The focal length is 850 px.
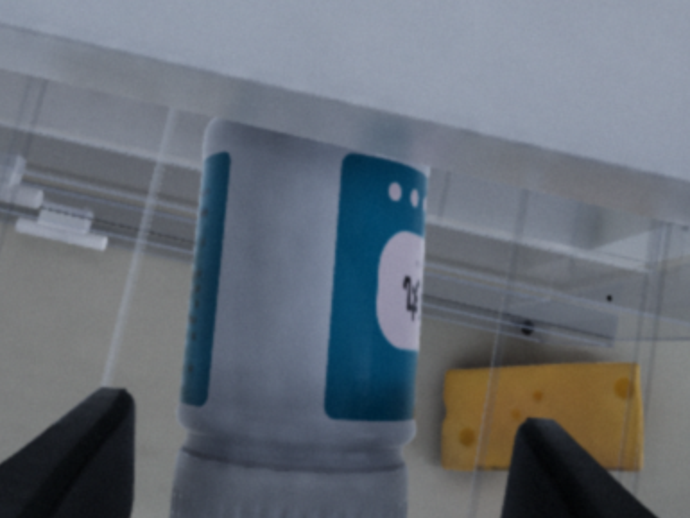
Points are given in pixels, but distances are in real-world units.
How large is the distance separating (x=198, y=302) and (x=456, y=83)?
6.1 centimetres

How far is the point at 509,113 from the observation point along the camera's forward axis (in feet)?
0.267

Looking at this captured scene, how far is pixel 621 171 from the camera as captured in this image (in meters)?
0.083

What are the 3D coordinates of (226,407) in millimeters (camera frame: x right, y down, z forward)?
(-16, 21, 119)

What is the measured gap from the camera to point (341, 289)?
0.392 feet

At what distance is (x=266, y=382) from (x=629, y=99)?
6.2 cm

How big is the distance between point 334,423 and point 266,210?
3.1cm

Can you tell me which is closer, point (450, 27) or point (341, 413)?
point (450, 27)

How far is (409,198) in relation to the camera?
128 mm

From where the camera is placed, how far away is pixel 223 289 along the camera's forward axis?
0.122 m

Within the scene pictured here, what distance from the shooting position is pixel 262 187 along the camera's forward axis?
4.78 inches

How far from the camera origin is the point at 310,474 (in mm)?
117

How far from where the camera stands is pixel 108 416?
0.356 feet

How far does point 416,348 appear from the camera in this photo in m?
0.131

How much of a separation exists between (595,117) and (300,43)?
0.097 ft

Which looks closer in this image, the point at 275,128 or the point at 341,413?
the point at 275,128

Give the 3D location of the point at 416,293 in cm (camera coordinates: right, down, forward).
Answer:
(1.1, 0.5, 13.0)

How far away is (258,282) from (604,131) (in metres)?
0.055

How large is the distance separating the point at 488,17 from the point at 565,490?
0.179 ft

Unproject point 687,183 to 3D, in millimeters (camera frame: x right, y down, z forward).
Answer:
(33, -7, 82)

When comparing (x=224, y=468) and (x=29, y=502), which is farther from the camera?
(x=224, y=468)
